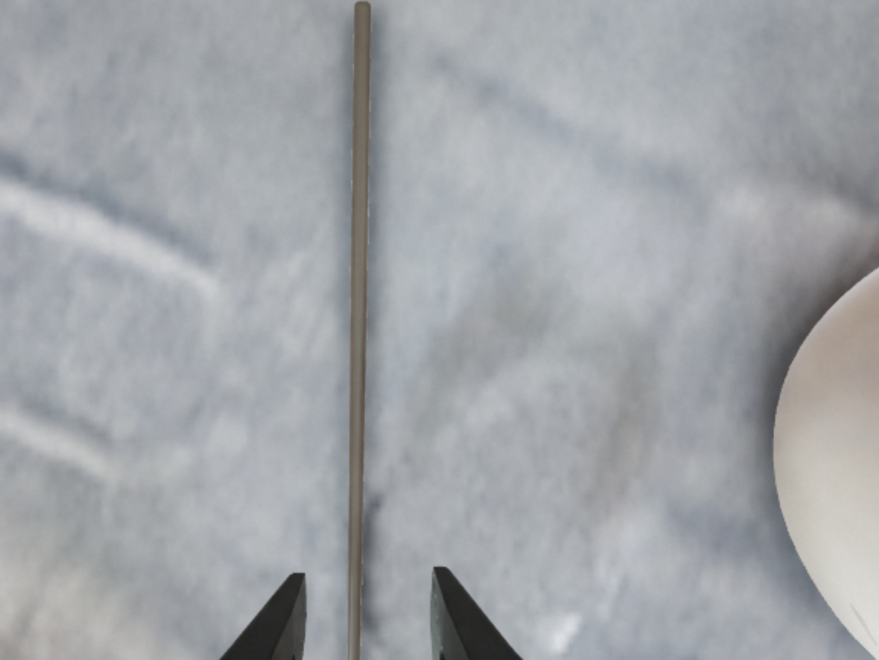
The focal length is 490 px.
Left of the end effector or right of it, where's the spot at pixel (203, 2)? Left.
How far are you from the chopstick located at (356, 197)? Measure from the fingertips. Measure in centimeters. 11.4 centimeters.
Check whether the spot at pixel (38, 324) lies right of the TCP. No.
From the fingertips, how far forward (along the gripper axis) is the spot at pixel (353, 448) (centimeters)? 5.6 centimeters.
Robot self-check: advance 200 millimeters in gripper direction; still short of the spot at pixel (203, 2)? No.
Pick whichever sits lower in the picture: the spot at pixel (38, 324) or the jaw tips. The jaw tips.
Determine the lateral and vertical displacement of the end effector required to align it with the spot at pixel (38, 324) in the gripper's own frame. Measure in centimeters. 11.2 centimeters left / 4.0 centimeters up.
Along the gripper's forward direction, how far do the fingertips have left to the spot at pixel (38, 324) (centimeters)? 7.3 centimeters.
